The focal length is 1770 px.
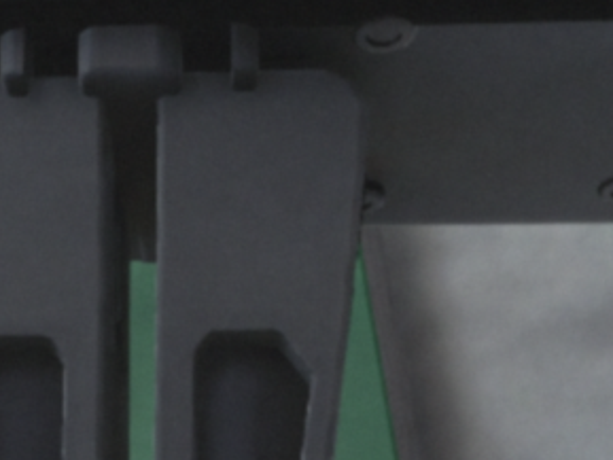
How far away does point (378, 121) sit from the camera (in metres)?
0.155

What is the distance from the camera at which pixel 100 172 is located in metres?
0.136

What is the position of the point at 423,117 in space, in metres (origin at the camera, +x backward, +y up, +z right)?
(-0.155, 0.010, 0.010)

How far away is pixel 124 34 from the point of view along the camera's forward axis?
0.446 feet

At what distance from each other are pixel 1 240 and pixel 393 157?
42 millimetres

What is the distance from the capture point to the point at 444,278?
1.421 ft

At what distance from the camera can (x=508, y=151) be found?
0.529ft

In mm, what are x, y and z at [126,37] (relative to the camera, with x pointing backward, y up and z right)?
(-136, 15, -14)

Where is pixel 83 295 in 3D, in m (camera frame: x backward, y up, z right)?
(-0.132, -0.005, -0.017)

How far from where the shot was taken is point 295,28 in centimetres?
13.8

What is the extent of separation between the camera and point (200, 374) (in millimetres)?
134

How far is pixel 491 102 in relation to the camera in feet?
0.502

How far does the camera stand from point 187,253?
0.438 feet
